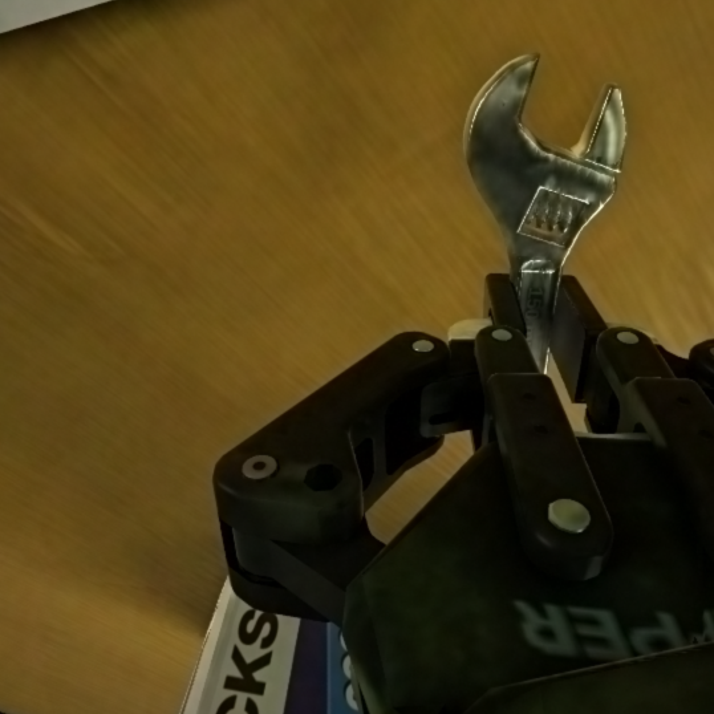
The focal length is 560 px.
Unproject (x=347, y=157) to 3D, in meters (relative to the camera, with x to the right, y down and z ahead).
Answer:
(-0.003, -0.070, 0.190)

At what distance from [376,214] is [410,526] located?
14.1 cm

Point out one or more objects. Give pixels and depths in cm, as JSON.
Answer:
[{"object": "silver adjustable wrench", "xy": [504, 158], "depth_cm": 13.2}]

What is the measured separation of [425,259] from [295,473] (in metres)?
0.140

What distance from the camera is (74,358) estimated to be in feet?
0.896

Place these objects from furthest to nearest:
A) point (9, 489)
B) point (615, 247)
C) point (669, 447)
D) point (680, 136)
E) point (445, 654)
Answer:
point (9, 489)
point (615, 247)
point (680, 136)
point (669, 447)
point (445, 654)

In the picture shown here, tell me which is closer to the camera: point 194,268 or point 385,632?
point 385,632

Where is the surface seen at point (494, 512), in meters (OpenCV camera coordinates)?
(0.021, 0.023, 0.085)

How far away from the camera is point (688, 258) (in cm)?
19.8

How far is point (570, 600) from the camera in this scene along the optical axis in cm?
7.2

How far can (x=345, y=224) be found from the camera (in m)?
0.208

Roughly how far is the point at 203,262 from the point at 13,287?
87 millimetres

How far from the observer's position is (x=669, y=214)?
188 mm

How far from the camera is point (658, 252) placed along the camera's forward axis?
199 mm

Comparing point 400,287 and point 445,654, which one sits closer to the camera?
point 445,654

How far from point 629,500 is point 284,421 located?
58mm

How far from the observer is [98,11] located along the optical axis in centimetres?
16.9

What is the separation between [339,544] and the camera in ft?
0.293
